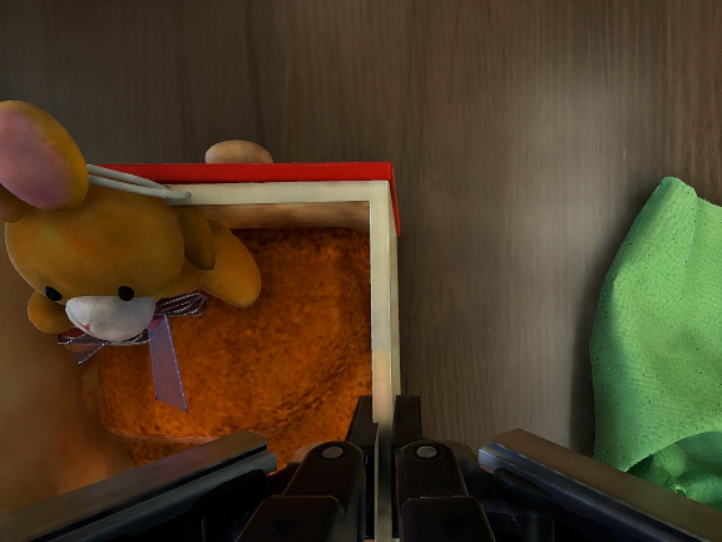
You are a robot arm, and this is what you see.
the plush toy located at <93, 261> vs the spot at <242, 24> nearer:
plush toy located at <93, 261>
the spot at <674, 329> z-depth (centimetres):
18.2
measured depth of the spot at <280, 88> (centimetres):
21.0
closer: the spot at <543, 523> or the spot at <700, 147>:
spot at <543, 523>
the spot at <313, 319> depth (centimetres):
14.5
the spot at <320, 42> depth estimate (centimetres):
20.7
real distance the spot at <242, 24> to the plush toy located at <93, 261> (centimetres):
15.8
